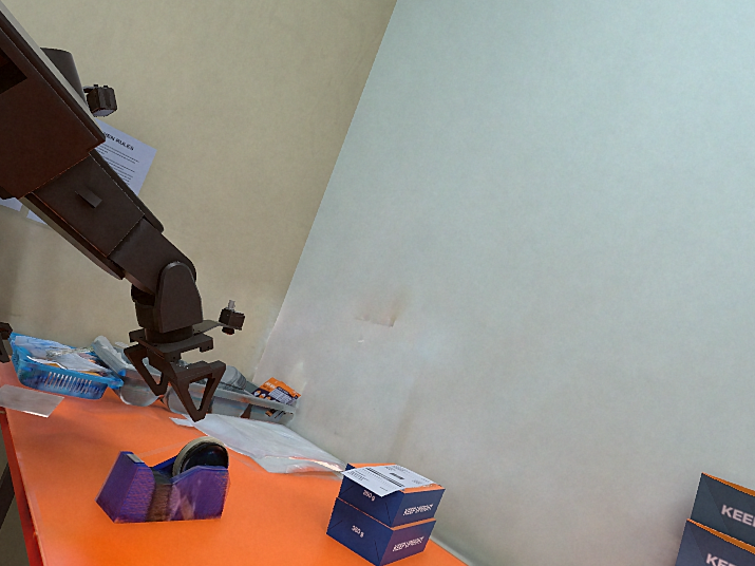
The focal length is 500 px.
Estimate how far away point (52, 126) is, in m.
0.41
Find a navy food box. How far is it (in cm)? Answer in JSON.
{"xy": [714, 550], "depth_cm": 58.6}
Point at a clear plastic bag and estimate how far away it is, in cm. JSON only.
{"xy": [6, 397], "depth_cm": 90.2}
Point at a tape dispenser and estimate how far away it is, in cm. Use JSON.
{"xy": [123, 483], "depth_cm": 62.4}
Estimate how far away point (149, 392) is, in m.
1.19
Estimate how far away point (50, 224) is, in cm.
49.6
